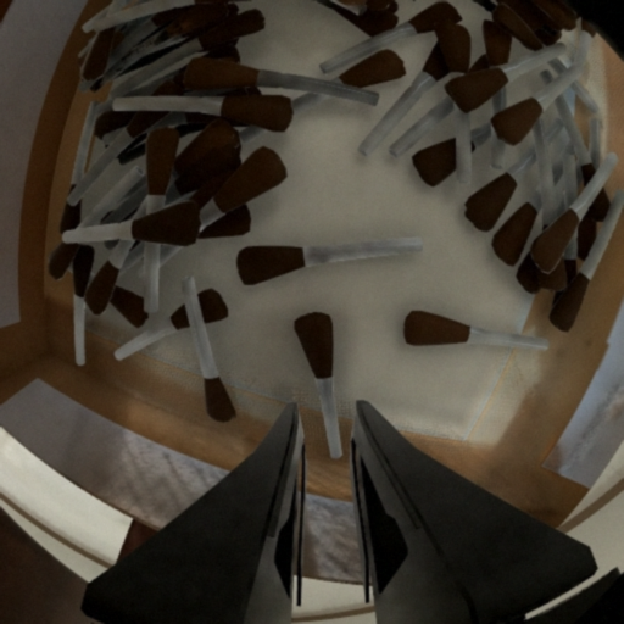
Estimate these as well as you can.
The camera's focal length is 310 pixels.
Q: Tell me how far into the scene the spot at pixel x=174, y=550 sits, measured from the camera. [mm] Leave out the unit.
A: 30
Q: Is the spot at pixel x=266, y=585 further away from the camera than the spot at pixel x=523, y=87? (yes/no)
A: no
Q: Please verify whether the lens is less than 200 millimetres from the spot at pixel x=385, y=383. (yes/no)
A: yes
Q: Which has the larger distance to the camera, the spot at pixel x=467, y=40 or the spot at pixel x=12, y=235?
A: spot at pixel x=12, y=235
